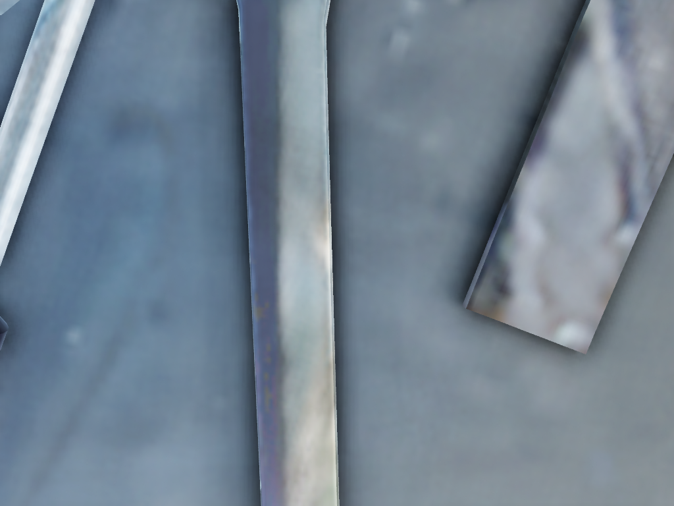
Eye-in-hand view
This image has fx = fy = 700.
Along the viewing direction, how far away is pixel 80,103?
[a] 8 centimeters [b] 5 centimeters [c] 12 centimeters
c
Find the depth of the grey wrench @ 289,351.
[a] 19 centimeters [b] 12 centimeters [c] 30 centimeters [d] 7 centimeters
b
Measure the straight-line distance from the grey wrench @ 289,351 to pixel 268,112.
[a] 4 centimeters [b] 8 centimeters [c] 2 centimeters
a
